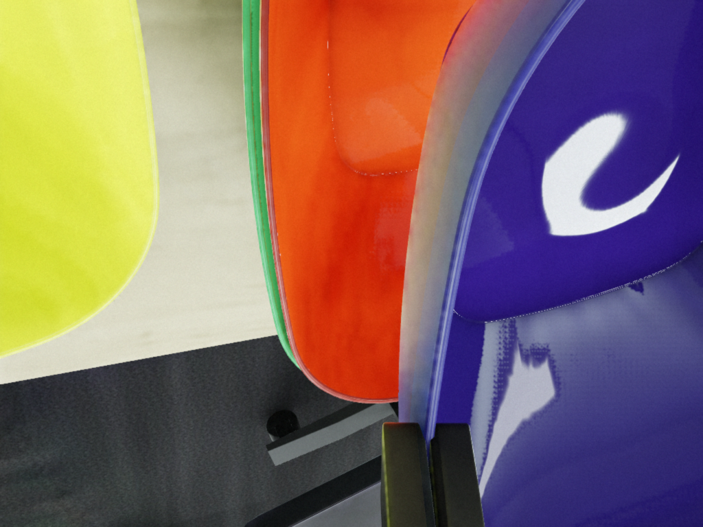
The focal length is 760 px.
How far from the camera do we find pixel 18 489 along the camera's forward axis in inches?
61.06

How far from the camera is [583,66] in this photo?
0.193 meters

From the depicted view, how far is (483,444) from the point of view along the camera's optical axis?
0.223 meters

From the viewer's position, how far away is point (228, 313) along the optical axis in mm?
341

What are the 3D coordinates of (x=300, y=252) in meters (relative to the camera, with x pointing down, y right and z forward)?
(-0.004, -0.018, 0.263)

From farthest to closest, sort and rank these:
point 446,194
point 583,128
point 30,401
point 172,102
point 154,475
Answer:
point 154,475 > point 30,401 > point 172,102 > point 583,128 > point 446,194

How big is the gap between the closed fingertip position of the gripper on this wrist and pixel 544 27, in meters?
0.077

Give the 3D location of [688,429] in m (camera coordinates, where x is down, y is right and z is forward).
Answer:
(0.053, 0.107, 0.242)

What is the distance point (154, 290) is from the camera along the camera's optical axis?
1.046 ft

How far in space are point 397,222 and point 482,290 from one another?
0.086 meters

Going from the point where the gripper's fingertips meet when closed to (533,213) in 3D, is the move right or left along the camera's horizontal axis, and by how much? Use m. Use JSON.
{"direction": "right", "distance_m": 0.040}

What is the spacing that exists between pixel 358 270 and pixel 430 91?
2.97 inches

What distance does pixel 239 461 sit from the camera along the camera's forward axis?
5.767 ft

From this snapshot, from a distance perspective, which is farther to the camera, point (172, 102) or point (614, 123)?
point (172, 102)

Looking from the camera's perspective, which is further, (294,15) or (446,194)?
(294,15)

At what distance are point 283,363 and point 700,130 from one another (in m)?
1.449

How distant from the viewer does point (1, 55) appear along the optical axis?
225mm

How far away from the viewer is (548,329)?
0.797ft

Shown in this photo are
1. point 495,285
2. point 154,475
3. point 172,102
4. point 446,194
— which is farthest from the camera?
point 154,475

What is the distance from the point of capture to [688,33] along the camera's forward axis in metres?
0.201

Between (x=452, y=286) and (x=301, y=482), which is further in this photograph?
(x=301, y=482)

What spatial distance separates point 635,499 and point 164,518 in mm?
1711

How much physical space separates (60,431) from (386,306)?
1.387 metres

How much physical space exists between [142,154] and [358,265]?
116mm

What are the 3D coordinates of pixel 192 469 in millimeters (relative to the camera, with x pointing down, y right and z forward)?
(463, -358, 1712)

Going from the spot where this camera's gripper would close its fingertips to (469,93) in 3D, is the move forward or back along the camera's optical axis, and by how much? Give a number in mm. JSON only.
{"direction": "back", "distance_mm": 32}

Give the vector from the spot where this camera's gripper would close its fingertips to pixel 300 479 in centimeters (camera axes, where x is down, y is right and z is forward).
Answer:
(49.9, -13.9, 174.9)
